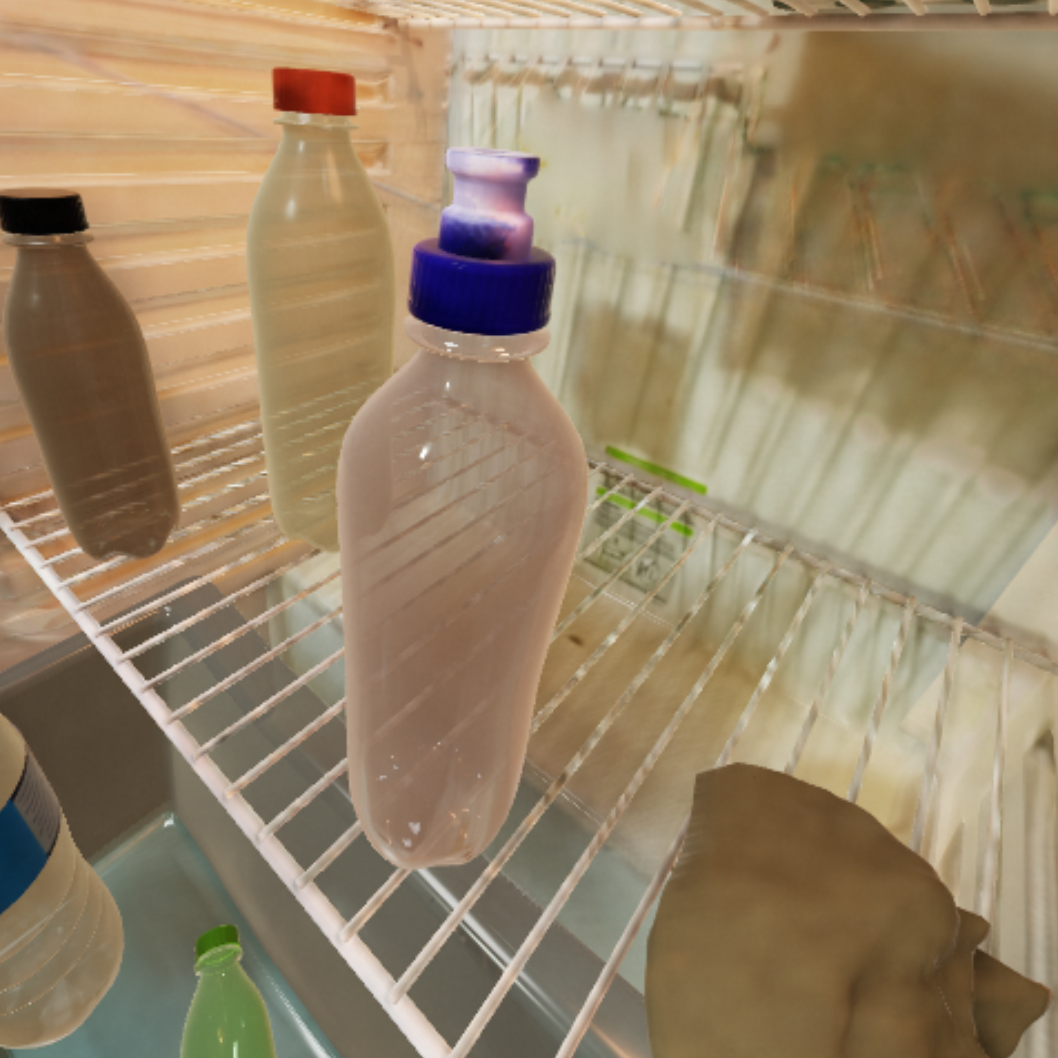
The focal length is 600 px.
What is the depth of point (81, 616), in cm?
28.1
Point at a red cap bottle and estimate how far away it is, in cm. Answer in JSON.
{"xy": [332, 292], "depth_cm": 24.6}
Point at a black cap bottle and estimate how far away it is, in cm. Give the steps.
Pixel: (130, 487)
Edges: (37, 236), (145, 557)
Span in the image = sqrt((145 - 37)**2 + (557 - 236)**2) = 339 px
Actual span ~ 15.1 cm
Depth = focal length * actual span / span in the image = 600 * 15.1 / 339 = 26.7 cm
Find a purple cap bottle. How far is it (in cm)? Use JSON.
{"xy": [490, 434], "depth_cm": 11.3}
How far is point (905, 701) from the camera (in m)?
0.405
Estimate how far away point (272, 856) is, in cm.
20.0
